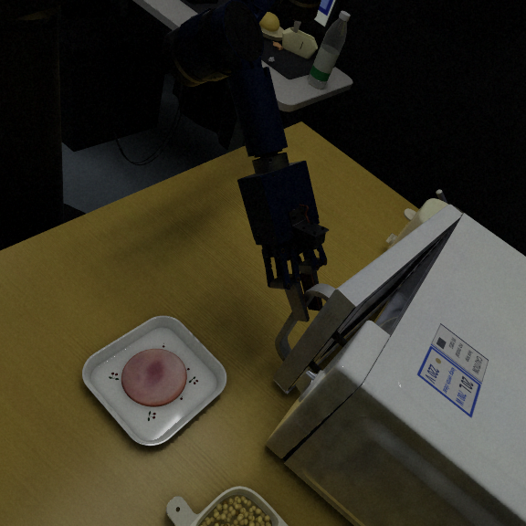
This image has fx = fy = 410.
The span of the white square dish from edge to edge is 5.9 inches.
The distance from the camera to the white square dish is 20.7 inches.
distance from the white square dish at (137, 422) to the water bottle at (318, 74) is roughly 43.2 inches
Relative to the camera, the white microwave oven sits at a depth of 18.0 inches.
